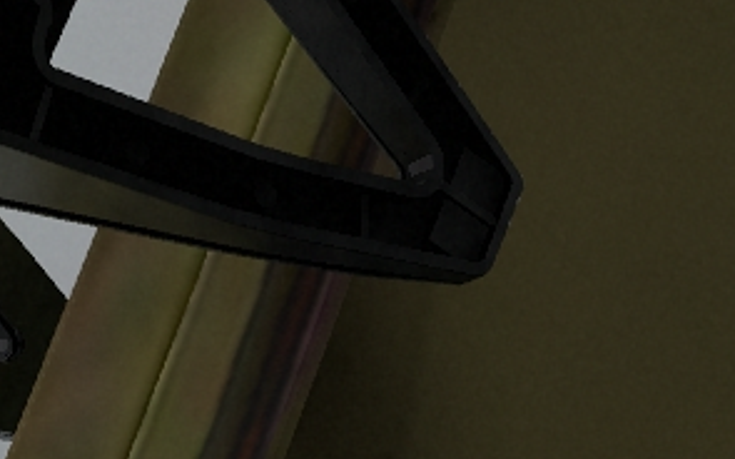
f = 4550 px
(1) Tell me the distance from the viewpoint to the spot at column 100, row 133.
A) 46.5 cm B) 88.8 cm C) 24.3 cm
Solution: A) 46.5 cm
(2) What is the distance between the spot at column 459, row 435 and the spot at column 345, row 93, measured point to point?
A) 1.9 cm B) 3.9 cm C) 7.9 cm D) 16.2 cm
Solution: B) 3.9 cm
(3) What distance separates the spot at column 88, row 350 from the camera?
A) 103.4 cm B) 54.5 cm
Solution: B) 54.5 cm
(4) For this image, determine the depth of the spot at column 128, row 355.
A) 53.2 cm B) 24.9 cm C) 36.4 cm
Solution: A) 53.2 cm
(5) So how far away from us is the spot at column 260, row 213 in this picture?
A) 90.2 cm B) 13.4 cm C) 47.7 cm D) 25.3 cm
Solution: C) 47.7 cm
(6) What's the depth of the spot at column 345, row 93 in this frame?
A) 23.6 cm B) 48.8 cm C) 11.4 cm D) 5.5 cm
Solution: B) 48.8 cm
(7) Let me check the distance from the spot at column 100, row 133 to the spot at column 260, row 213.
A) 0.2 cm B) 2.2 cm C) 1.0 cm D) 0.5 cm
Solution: B) 2.2 cm
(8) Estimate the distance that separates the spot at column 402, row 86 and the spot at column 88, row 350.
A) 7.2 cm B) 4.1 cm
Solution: A) 7.2 cm
